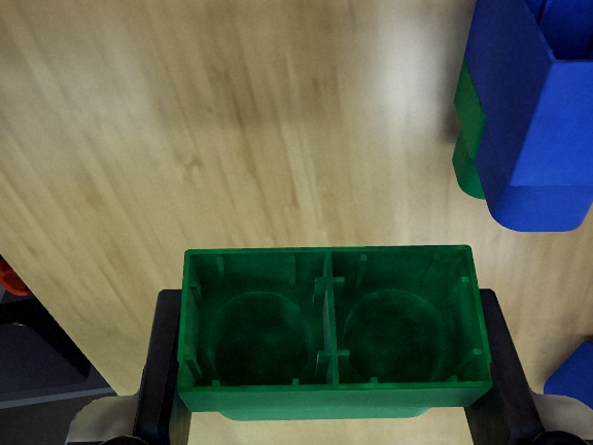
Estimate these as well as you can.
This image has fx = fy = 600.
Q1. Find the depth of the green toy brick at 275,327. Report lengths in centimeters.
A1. ~16.0 cm

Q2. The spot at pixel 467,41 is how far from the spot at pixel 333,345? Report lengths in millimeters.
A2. ~122 mm

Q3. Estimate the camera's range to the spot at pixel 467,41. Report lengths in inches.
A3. ~7.7 in

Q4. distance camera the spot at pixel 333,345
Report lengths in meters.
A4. ~0.121 m

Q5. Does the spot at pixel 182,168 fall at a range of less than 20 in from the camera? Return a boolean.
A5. True

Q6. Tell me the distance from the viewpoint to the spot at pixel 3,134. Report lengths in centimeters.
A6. ~22.6 cm

